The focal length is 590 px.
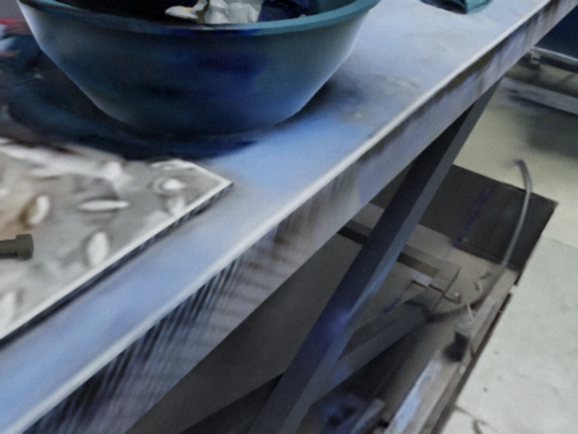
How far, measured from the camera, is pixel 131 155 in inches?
12.20

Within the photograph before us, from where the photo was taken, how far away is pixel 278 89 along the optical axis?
0.31m

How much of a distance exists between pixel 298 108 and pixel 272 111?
32 millimetres

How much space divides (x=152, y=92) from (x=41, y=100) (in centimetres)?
9.6

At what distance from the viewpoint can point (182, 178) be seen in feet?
0.97

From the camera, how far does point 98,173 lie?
0.968 feet

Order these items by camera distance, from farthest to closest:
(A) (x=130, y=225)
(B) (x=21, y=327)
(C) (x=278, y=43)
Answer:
1. (C) (x=278, y=43)
2. (A) (x=130, y=225)
3. (B) (x=21, y=327)

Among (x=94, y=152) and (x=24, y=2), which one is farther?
(x=94, y=152)

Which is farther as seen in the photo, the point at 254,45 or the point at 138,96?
the point at 138,96

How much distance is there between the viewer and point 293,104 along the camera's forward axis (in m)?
0.34

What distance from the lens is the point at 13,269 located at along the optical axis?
0.24 metres

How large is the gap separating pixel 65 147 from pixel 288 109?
0.13 meters

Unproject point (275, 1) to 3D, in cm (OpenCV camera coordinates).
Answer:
(-0.8, -13.8, 37.5)

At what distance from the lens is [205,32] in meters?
0.26

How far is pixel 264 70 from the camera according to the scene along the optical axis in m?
0.29

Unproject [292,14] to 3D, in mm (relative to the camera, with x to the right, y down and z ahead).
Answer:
(2, -128, 374)

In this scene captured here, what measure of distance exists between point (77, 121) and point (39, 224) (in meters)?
0.10

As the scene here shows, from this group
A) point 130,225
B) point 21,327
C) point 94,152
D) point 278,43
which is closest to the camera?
point 21,327

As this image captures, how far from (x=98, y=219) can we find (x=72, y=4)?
0.661 feet

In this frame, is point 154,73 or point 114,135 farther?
point 114,135

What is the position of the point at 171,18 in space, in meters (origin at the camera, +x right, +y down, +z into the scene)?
(-0.089, -0.150, 0.444)

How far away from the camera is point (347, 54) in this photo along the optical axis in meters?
0.34
